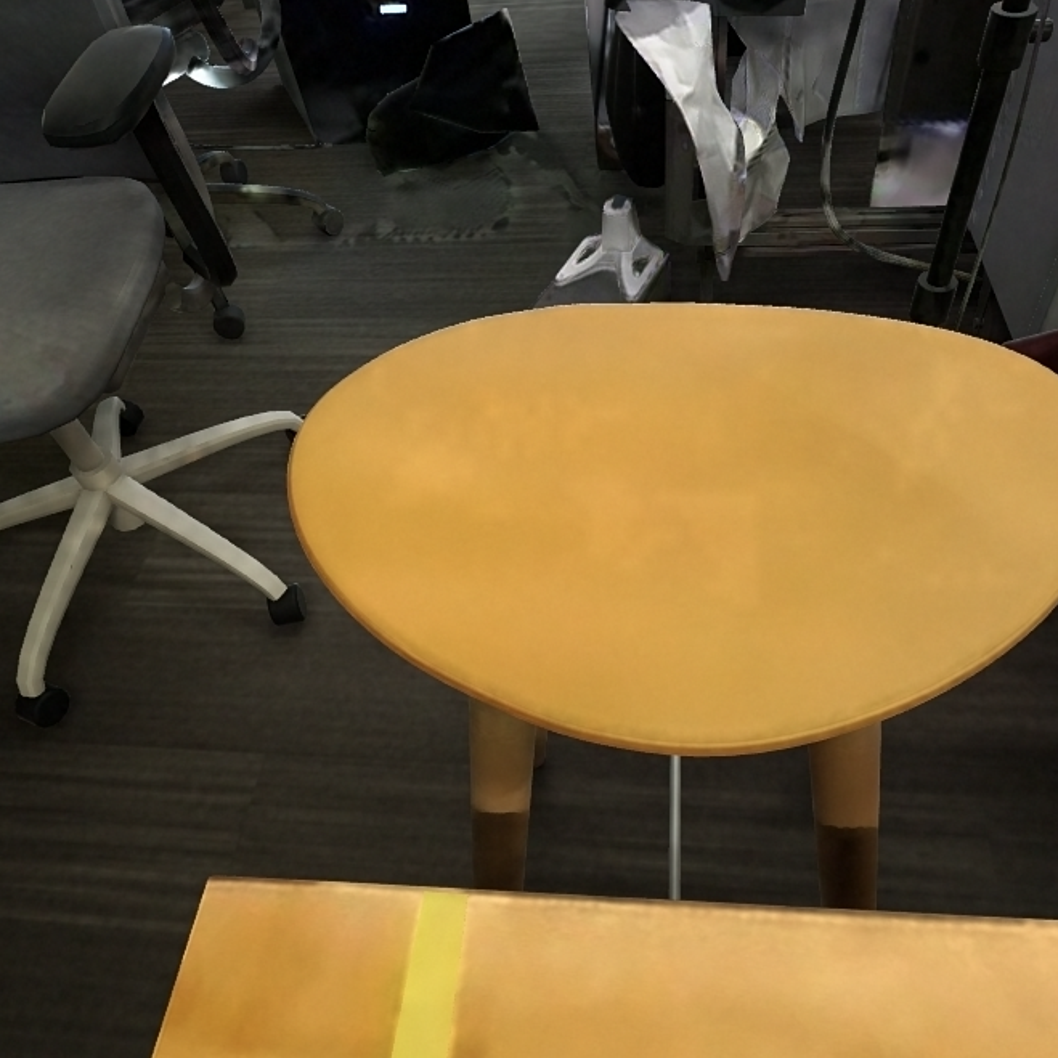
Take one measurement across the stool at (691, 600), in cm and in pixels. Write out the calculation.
Actual size ≈ 33.5 cm
Edge pixels: (323, 582), (1041, 619)
Size in the image = sqrt((1041 - 323)^2 + (619 - 582)^2) = 719 px
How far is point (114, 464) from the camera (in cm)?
141.8
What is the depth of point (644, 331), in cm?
59.1
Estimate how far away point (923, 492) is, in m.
0.46
